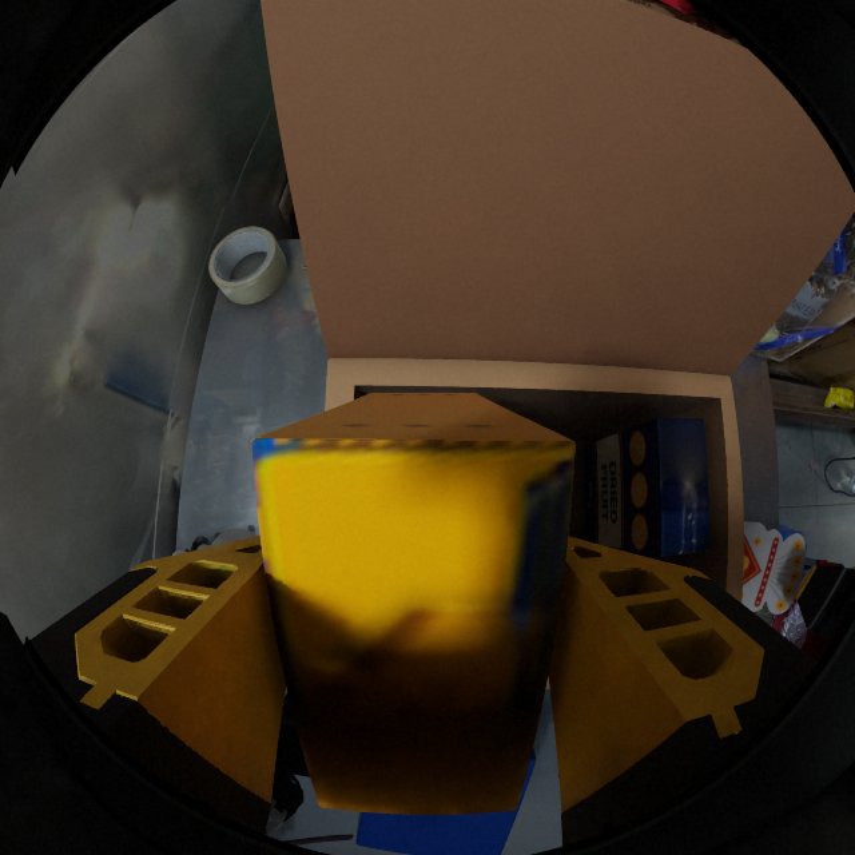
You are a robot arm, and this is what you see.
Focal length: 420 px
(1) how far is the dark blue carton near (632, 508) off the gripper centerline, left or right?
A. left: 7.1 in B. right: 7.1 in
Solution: B
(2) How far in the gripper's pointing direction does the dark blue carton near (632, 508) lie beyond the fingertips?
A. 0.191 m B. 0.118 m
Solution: A
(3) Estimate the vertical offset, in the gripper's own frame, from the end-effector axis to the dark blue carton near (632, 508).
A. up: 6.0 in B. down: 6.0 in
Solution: B
